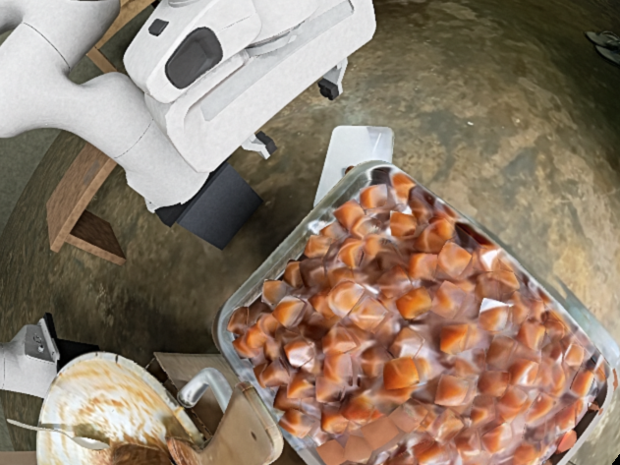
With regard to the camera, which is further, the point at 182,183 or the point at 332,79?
the point at 182,183

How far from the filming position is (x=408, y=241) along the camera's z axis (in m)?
0.24

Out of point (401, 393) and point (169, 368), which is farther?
point (169, 368)

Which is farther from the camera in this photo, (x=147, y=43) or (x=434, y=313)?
(x=434, y=313)

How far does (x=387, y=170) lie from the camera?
0.26 meters

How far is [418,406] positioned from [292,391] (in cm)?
10.1

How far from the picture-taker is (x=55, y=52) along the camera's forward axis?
0.559ft

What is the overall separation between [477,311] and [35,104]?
0.49 m

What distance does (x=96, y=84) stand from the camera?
247 millimetres

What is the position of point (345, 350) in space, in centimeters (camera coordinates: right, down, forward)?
(2.8, 9.1, 20.2)

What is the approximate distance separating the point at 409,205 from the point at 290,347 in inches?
6.63

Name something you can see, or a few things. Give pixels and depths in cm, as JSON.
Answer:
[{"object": "wooden spatula", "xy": [238, 442], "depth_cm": 11.5}, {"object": "brown wooden furniture", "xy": [65, 215], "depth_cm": 46.7}, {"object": "tray", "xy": [237, 300], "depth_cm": 26.8}, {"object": "orange-pink chunk", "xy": [456, 390], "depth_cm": 15.9}]

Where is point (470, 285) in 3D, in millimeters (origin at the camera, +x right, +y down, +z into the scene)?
(139, 47, 213)

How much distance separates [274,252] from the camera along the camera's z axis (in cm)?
27.0

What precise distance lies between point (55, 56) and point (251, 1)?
0.29 meters

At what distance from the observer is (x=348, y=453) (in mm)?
171

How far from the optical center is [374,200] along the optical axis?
25.4 centimetres

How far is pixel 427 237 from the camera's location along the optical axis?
0.23 meters
